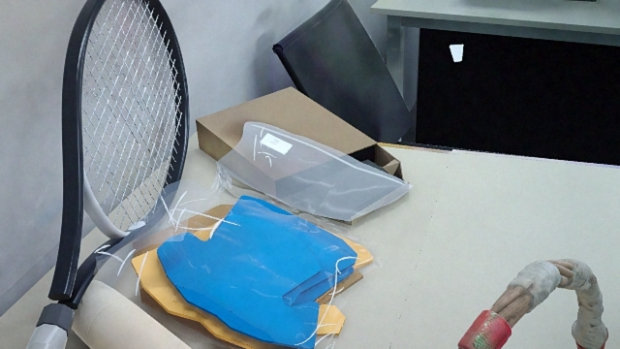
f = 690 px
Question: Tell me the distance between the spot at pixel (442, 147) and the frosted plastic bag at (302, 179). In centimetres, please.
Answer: ~87.7cm

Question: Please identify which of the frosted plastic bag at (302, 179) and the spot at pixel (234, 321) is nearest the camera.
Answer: The spot at pixel (234, 321) is nearer.

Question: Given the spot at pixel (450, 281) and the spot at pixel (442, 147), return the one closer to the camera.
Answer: Closer: the spot at pixel (450, 281)

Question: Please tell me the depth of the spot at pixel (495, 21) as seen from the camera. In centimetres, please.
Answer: Roughly 166.1cm from the viewpoint.

